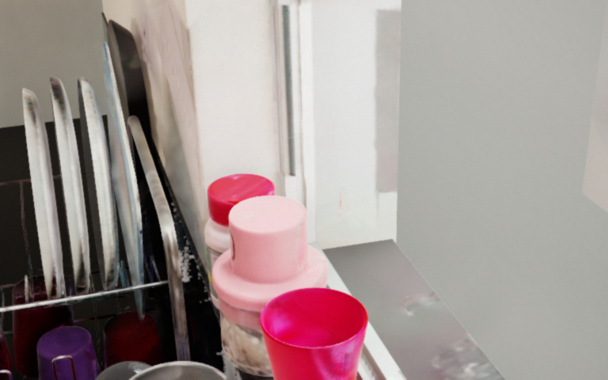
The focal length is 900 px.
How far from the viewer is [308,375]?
1.907 ft

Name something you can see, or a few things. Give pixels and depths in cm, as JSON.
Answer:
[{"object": "wire dish rack", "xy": [161, 201], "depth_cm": 83.5}, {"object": "red plastic cup", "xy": [318, 344], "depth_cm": 64.2}, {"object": "white plate", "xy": [100, 180], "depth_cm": 79.7}, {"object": "thin tray", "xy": [134, 248], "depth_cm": 82.8}]

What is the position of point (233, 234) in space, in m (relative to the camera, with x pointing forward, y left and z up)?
(0.656, 0.051, -0.033)

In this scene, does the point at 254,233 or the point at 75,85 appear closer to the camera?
the point at 254,233

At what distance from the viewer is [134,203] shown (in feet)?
2.50

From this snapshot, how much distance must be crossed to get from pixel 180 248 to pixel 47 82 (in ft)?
2.79

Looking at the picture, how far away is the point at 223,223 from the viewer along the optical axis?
724 mm

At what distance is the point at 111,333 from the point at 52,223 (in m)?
0.15

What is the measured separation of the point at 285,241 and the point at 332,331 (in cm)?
7.2

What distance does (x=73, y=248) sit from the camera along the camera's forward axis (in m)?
0.80

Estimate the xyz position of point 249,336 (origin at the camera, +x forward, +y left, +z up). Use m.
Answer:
(0.670, 0.040, -0.109)

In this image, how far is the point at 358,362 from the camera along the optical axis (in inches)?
23.65

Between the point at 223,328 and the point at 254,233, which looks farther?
the point at 223,328

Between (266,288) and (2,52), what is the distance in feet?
3.83

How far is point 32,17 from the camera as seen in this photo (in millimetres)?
1635

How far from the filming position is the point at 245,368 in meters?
0.69

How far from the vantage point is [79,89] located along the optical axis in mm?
933
